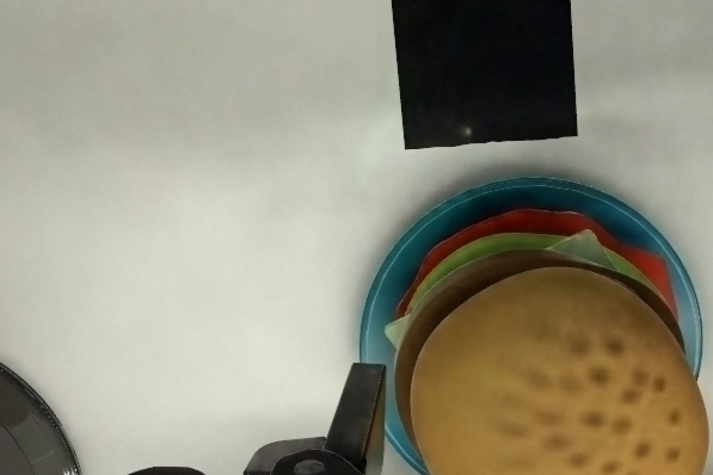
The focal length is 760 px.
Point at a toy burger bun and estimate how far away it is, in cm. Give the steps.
Position in the image: (551, 363)
Endpoints: (410, 393), (701, 393)
Size in the image = 701 - 410 = 291 px
True size ~ 6.3 cm
Distance = focal length * true size / size in the image = 760 * 6.3 / 291 = 16.5 cm
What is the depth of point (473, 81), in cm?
21.5
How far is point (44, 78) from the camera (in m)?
0.216
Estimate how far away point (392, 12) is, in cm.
21.2
